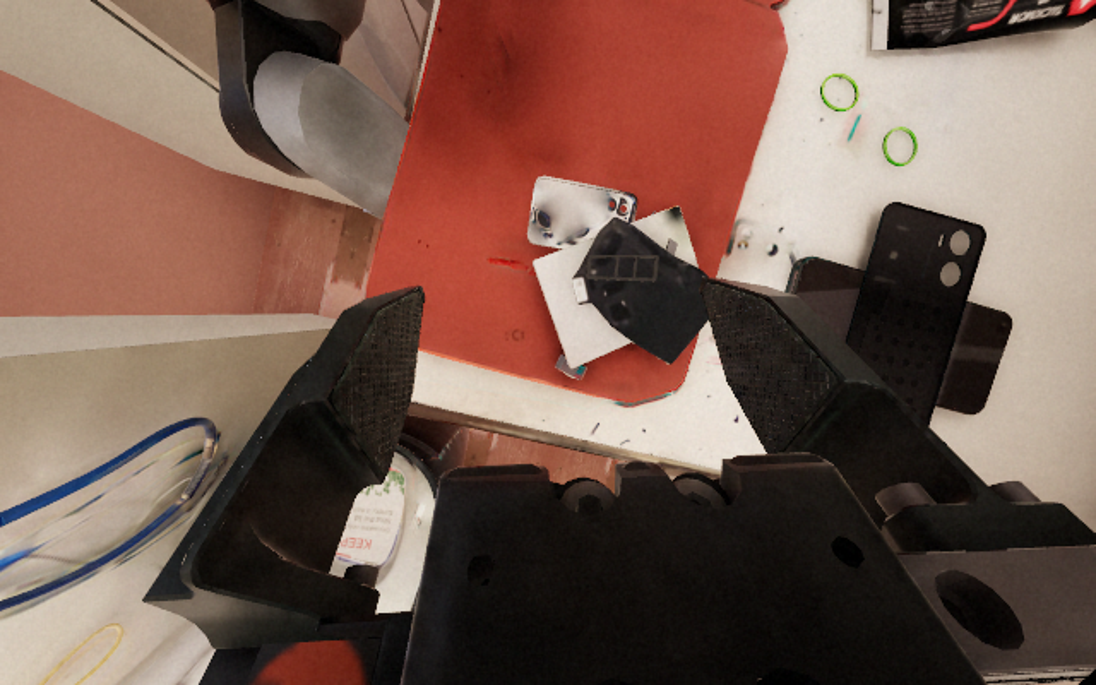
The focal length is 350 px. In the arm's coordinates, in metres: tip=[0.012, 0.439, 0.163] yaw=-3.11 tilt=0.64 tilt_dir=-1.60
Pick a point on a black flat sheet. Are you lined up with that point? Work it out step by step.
Black flat sheet: at (643, 315)
Where the gripper would land if lowered straight down: (540, 299)
Gap right in the picture ≈ 0.055 m
Gap up in the picture ≈ -0.012 m
Picture right, in the arm's axes = (cos(yaw), sin(yaw)) = (cos(-3.11), sin(-3.11)) = (-1.000, -0.032)
Picture up, in the arm's axes = (-sin(yaw), cos(yaw)) = (0.032, -1.000)
Move = gap right × picture right + gap up × picture up = 0.055 × (-1.000, -0.032) + (-0.012) × (0.032, -1.000) = (-0.055, 0.010) m
Goal = tip + move = (0.012, 0.439) + (-0.055, 0.010) = (-0.043, 0.449) m
Distance to move = √((-0.055)² + 0.010²) = 0.056 m
Lined up (within 0.02 m)? 0.056 ≥ 0.02, so no
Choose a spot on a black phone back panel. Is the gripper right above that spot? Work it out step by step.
Black phone back panel: at (908, 256)
Where the gripper would land if lowered straight down: (540, 299)
Gap right in the picture ≈ 0.235 m
Gap up in the picture ≈ 0.021 m
Picture right, in the arm's axes = (cos(yaw), sin(yaw)) = (cos(-3.11), sin(-3.11)) = (-1.000, -0.032)
Picture up, in the arm's axes = (-sin(yaw), cos(yaw)) = (0.032, -1.000)
Move = gap right × picture right + gap up × picture up = 0.235 × (-1.000, -0.032) + 0.021 × (0.032, -1.000) = (-0.234, -0.029) m
Goal = tip + move = (0.012, 0.439) + (-0.234, -0.029) = (-0.222, 0.410) m
Distance to move = √((-0.234)² + (-0.029)²) = 0.236 m
Lined up (within 0.02 m)? 0.236 ≥ 0.02, so no
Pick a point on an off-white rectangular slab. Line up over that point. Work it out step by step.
Off-white rectangular slab: at (579, 329)
Where the gripper would land if lowered straight down: (540, 299)
Gap right in the picture ≈ 0.020 m
Gap up in the picture ≈ -0.019 m
Picture right, in the arm's axes = (cos(yaw), sin(yaw)) = (cos(-3.11), sin(-3.11)) = (-1.000, -0.032)
Picture up, in the arm's axes = (-sin(yaw), cos(yaw)) = (0.032, -1.000)
Move = gap right × picture right + gap up × picture up = 0.020 × (-1.000, -0.032) + (-0.019) × (0.032, -1.000) = (-0.021, 0.018) m
Goal = tip + move = (0.012, 0.439) + (-0.021, 0.018) = (-0.009, 0.457) m
Distance to move = √((-0.021)² + 0.018²) = 0.028 m
Lined up before moving (within 0.02 m)? 0.028 ≥ 0.02, so no
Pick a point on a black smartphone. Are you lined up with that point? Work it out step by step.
Black smartphone: at (982, 322)
Where the gripper would land if lowered straight down: (540, 299)
Gap right in the picture ≈ 0.292 m
Gap up in the picture ≈ -0.023 m
Picture right, in the arm's axes = (cos(yaw), sin(yaw)) = (cos(-3.11), sin(-3.11)) = (-1.000, -0.032)
Picture up, in the arm's axes = (-sin(yaw), cos(yaw)) = (0.032, -1.000)
Move = gap right × picture right + gap up × picture up = 0.292 × (-1.000, -0.032) + (-0.023) × (0.032, -1.000) = (-0.293, 0.014) m
Goal = tip + move = (0.012, 0.439) + (-0.293, 0.014) = (-0.281, 0.453) m
Distance to move = √((-0.293)² + 0.014²) = 0.293 m
Lined up (within 0.02 m)? 0.293 ≥ 0.02, so no
